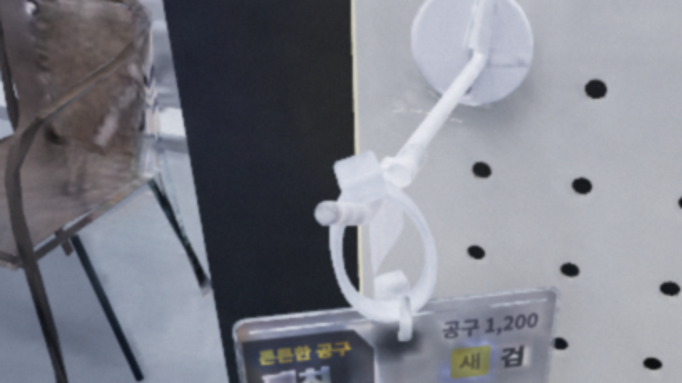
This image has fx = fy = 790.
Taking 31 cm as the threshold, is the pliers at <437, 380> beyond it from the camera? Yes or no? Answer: No.
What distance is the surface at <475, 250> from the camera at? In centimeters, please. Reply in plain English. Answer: It's roughly 32.9 cm from the lens.
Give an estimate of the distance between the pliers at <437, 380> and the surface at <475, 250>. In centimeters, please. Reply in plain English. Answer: Roughly 15.6 cm in a straight line.
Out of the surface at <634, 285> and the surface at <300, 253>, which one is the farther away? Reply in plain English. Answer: The surface at <300, 253> is further.
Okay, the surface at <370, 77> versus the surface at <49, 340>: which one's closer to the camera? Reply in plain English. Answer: The surface at <370, 77>, it seems.
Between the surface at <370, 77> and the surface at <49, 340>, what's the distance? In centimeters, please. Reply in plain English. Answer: I'd say 144.2 cm.
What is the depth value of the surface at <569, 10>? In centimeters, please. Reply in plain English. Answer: About 19.9 cm.
